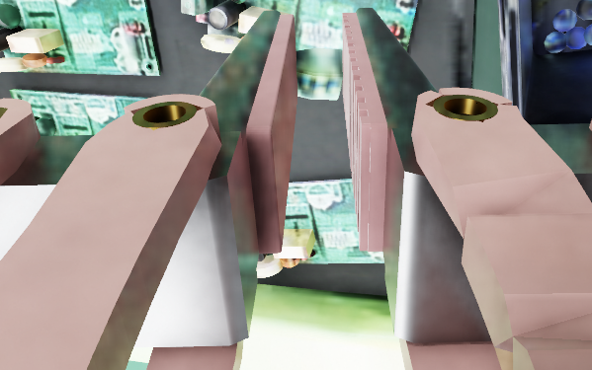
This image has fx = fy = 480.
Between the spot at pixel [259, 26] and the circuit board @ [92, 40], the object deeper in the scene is the circuit board @ [92, 40].
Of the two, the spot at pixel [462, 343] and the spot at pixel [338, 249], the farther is the spot at pixel [338, 249].
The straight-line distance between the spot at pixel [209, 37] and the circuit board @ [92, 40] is 3 inches.
